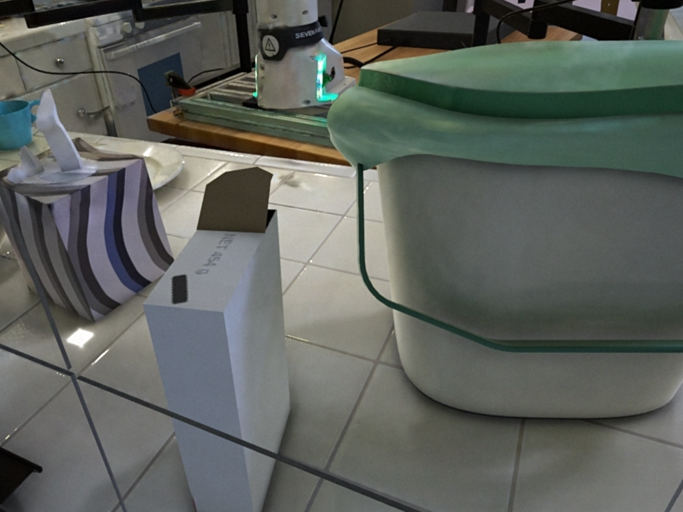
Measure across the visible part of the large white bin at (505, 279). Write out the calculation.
Real size ~ 24.4 cm
Edge pixels: (505, 43), (505, 418)
Size in the image = 418 - 43 = 375 px
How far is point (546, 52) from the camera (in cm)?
30.1
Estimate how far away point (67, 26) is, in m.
2.234
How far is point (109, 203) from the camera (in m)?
0.484
